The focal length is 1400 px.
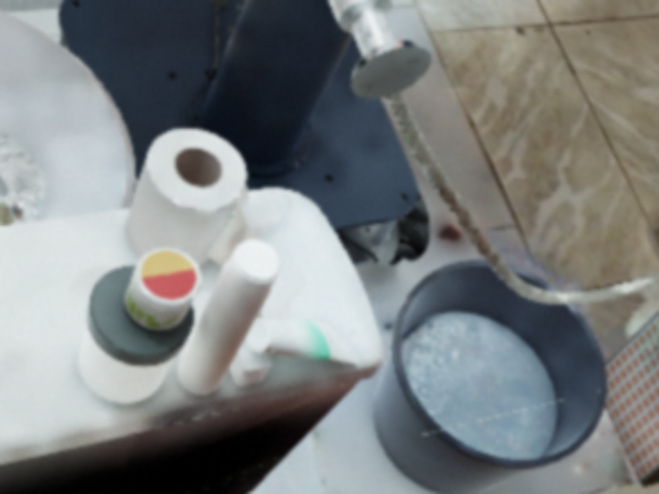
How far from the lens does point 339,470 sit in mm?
2217

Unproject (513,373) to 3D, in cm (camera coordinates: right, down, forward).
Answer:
(30.0, 20.6, 227.6)

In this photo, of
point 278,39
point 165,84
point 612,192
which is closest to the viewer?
point 278,39

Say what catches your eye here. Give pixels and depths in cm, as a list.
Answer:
- round open container (468, 314): 230.8 cm
- long white tube (240, 312): 119.4 cm

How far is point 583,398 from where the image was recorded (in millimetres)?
2199

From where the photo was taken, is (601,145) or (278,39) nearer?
(278,39)

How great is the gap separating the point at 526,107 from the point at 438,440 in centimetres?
90.7

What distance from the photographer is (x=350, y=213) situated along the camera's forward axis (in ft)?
7.014

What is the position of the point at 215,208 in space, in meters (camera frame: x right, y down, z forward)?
(-0.104, -0.035, 1.295)

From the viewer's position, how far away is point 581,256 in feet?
8.503

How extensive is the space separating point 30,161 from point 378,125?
70.0 cm

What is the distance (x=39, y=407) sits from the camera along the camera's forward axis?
1.273 metres

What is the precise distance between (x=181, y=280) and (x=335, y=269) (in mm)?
290

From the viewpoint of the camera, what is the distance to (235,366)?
133.4 centimetres

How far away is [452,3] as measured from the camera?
2829 mm

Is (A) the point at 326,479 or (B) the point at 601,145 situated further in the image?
(B) the point at 601,145

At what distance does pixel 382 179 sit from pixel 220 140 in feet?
2.869

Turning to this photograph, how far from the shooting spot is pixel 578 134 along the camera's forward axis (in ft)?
9.023
